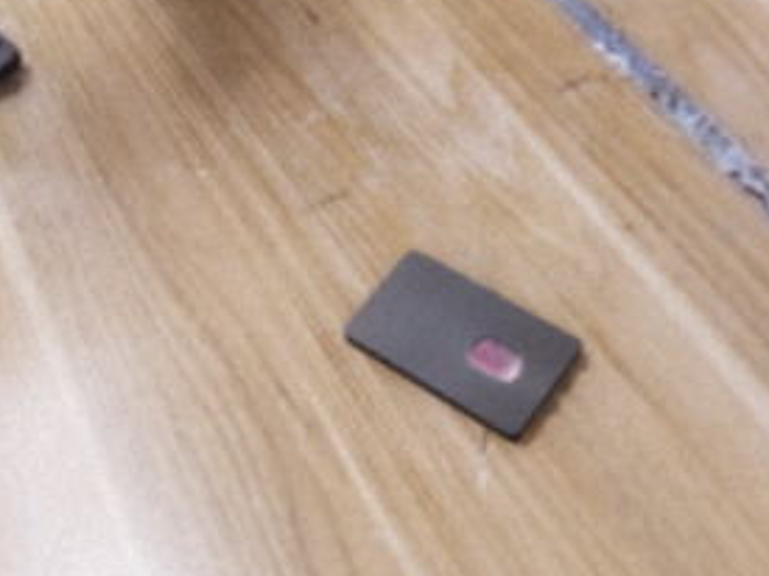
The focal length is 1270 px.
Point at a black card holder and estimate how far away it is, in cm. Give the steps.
Position in the image: (518, 373)
Opposite edges: (376, 288), (553, 396)
Span in the image = √((553 − 376)² + (396 − 288)²) = 207 px
Physical span ≈ 10.2 cm
Distance from the camera = focal length × physical span ÷ span in the image = 1270 × 10.2 ÷ 207 = 62.6 cm
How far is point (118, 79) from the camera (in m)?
0.77
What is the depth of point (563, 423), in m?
0.58
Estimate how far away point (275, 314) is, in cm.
64.4
